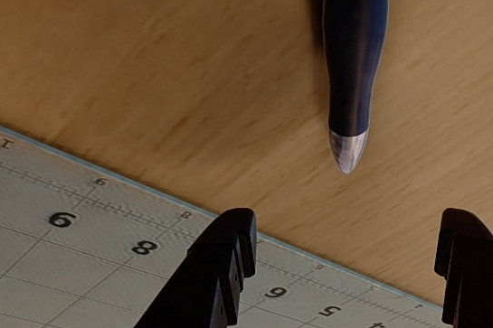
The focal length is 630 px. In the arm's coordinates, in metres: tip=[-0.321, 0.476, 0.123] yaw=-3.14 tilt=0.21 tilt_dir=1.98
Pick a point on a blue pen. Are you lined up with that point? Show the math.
Blue pen: pixel (361, 5)
Spot straight below the gripper: (312, 88)
Offset right in the picture ≈ 0.008 m
Offset up in the picture ≈ 0.032 m
Picture right, in the arm's axes = (cos(yaw), sin(yaw)) = (cos(-3.14), sin(-3.14)) = (-1.000, -0.002)
Picture up, in the arm's axes = (-sin(yaw), cos(yaw)) = (0.002, -1.000)
Move = offset right × picture right + offset up × picture up = 0.008 × (-1.000, -0.002) + 0.032 × (0.002, -1.000) = (-0.008, -0.032) m
Goal = tip + move = (-0.321, 0.476) + (-0.008, -0.032) = (-0.329, 0.444) m
Distance to move = √((-0.008)² + (-0.032)²) = 0.033 m
Lined up (within 0.02 m)? 0.033 ≥ 0.02, so no
